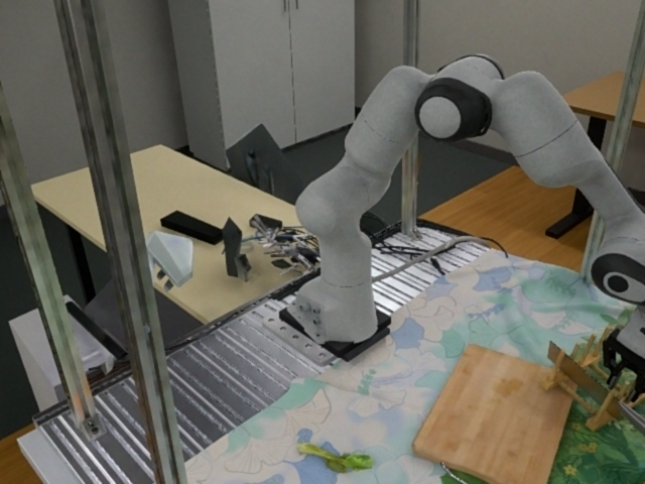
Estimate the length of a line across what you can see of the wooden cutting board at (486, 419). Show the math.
Physical size ~ 23.9 cm
Endpoints: (434, 403), (559, 442)
Apparent size = sqrt((559 - 434)**2 + (442 - 403)**2) = 131 px
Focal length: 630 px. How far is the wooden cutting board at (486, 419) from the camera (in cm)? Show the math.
Depth = focal length * physical size / apparent size = 630 * 23.9 / 131 = 114.9 cm
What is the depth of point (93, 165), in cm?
56.4
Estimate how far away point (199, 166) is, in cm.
244.4
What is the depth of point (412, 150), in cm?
172.6
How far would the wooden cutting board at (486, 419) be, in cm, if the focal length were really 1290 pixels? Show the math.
Depth = focal length * physical size / apparent size = 1290 * 23.9 / 131 = 235.4 cm
